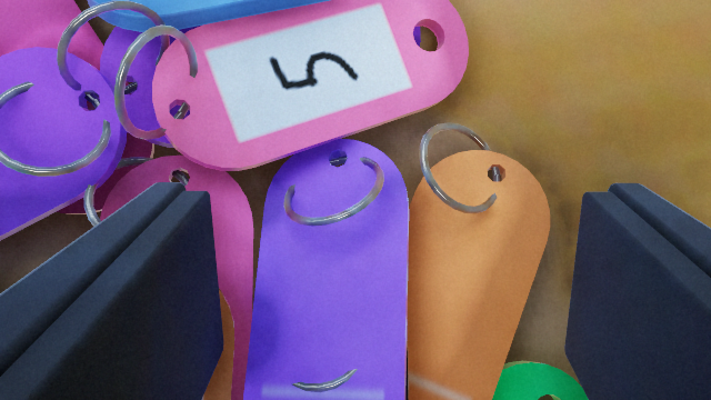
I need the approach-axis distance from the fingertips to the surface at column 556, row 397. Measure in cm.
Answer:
0.9 cm
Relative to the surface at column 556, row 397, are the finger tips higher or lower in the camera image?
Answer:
Higher
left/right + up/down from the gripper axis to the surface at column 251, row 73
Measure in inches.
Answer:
Left: 0.8 in, up: 0.9 in
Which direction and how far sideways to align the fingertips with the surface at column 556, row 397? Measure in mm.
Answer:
Right: 26 mm
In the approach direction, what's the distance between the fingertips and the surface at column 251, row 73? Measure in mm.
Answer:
18 mm
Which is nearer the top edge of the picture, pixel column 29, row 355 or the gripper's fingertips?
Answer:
The gripper's fingertips
